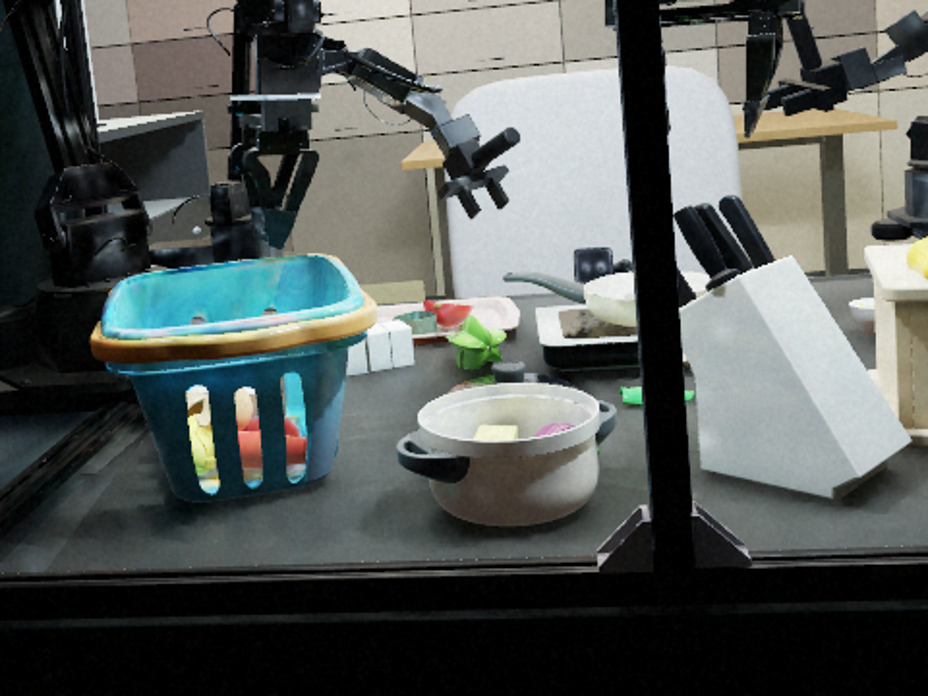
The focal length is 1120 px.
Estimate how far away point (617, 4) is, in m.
0.536
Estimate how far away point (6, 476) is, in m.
0.870
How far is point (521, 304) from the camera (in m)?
1.279
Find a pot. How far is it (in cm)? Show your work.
Position in the image: (495, 488)
Opposite edges: (396, 454), (596, 454)
Apparent size = 596 - 396 = 200 px
Physical size ≈ 12.4 cm
Depth = focal length × physical size / apparent size = 1120 × 12.4 / 200 = 69.4 cm
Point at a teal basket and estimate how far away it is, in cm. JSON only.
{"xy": [174, 347], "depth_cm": 70.4}
